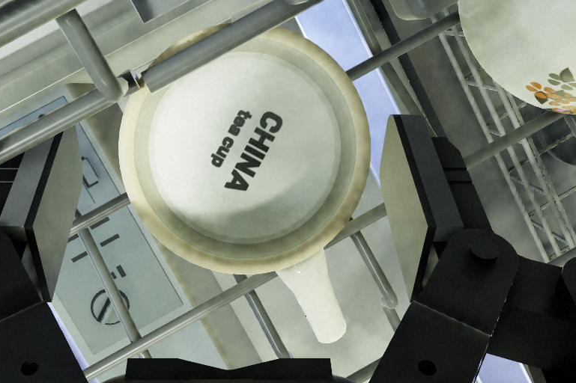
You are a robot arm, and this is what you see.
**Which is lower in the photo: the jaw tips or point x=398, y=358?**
point x=398, y=358

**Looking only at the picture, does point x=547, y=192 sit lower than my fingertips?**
yes

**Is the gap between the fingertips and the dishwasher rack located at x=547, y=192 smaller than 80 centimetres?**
yes

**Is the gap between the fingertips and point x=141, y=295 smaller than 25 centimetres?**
no

